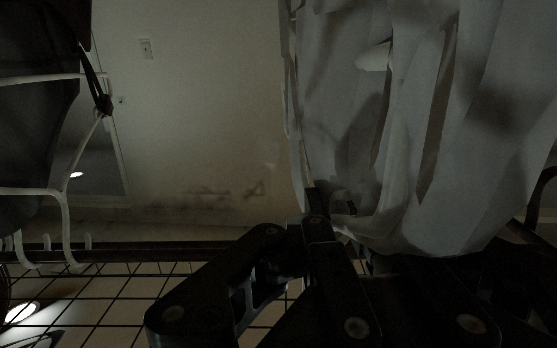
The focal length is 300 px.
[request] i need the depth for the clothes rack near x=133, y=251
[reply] Approx. 38.0 centimetres
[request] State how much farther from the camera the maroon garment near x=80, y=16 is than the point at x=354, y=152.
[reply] Approx. 27.4 centimetres
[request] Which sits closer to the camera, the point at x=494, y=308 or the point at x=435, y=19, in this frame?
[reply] The point at x=435, y=19
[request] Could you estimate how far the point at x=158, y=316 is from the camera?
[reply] Approx. 7.7 centimetres
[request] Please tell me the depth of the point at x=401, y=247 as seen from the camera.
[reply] Approx. 7.1 centimetres
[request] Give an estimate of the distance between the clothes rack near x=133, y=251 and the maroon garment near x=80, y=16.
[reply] Approx. 31.1 centimetres
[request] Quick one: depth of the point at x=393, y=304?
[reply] Approx. 8.0 centimetres
